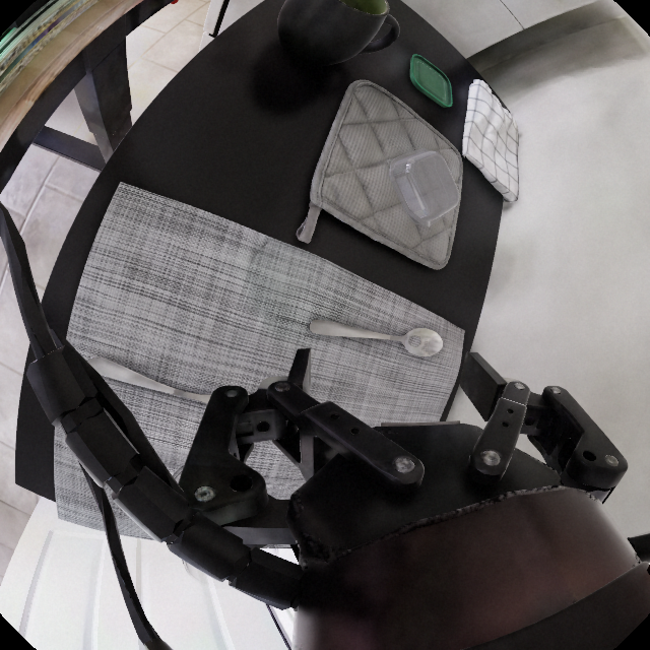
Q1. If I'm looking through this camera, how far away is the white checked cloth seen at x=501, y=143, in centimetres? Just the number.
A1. 41.7

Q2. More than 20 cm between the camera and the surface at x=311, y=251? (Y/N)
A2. Y

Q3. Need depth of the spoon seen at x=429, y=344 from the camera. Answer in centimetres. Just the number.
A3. 35.4

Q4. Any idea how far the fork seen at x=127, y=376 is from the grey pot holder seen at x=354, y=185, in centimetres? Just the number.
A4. 27.9

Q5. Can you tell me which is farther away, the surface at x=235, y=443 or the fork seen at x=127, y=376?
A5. fork seen at x=127, y=376

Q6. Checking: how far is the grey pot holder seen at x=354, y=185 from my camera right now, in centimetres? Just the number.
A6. 28.5

